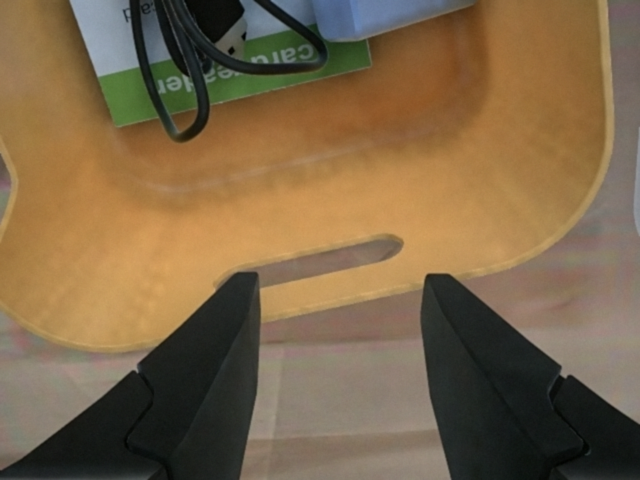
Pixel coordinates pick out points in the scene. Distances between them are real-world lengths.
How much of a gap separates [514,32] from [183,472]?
137 millimetres

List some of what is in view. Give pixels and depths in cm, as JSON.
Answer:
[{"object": "black bundled cord", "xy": [186, 31], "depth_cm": 14.8}]

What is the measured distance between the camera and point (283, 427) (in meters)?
0.258

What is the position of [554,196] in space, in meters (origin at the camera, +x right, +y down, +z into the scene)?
(0.052, -0.010, 0.142)

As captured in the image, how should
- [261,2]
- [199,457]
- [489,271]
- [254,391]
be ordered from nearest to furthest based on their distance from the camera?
[199,457] < [254,391] < [489,271] < [261,2]

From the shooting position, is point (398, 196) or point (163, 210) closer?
point (398, 196)

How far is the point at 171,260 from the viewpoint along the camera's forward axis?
178 mm

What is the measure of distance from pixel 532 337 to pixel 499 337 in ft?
0.537

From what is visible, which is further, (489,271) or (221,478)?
(489,271)

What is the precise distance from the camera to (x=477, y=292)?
0.768 ft

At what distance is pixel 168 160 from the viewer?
0.211m

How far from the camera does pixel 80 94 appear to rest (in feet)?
0.643

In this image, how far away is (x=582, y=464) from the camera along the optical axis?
65 millimetres

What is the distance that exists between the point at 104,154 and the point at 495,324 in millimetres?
151

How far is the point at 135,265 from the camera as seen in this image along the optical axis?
177mm

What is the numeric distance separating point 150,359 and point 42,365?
18.6 centimetres

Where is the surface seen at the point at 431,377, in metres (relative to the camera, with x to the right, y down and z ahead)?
(0.018, 0.023, 0.106)

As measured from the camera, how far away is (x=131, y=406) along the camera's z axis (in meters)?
0.074
